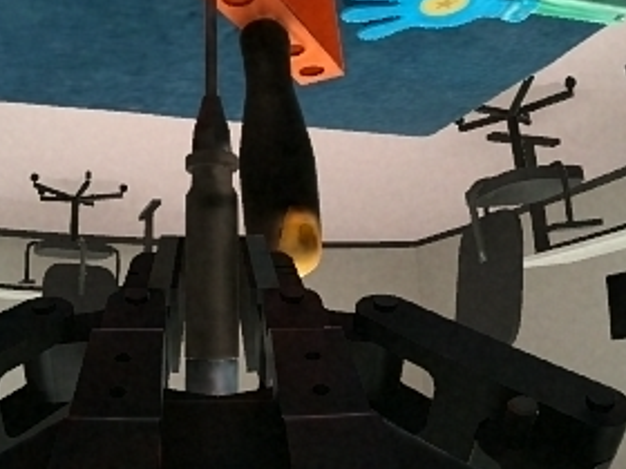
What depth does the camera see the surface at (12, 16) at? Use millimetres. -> 357 mm
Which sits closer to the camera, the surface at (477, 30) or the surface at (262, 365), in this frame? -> the surface at (262, 365)
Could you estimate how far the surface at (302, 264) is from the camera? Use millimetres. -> 191 mm
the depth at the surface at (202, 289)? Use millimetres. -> 149 mm
